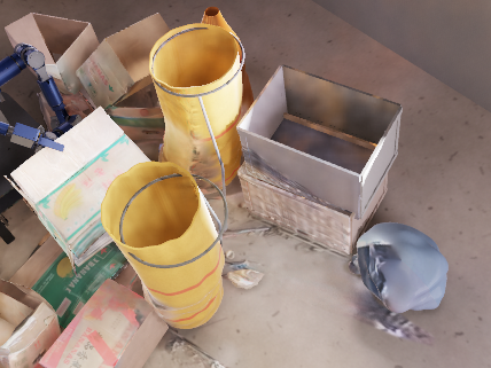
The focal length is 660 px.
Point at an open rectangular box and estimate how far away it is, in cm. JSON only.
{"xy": [287, 143], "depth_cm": 280.8}
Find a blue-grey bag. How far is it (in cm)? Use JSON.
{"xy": [388, 265], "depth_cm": 258.1}
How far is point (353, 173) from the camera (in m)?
2.336
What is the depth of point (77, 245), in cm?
238.0
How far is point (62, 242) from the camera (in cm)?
241.9
